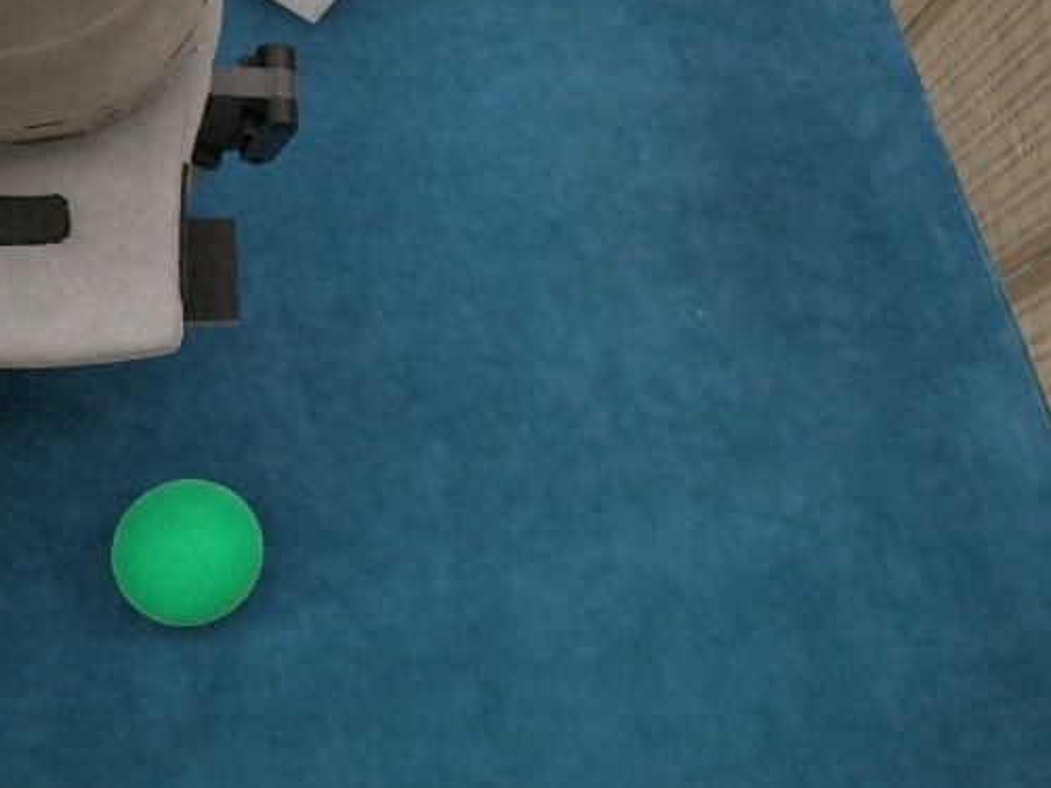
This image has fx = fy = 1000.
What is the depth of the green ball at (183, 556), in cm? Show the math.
True size ≈ 6.1 cm
Edges: (134, 606), (241, 499)
Size in pixels = √((241 − 134)² + (606 − 499)²) = 151 px
Depth = focal length × true size ÷ size in pixels = 1000 × 6.1 ÷ 151 = 40.4 cm
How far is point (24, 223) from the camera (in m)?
0.20
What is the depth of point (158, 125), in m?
0.21
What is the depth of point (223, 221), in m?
0.24
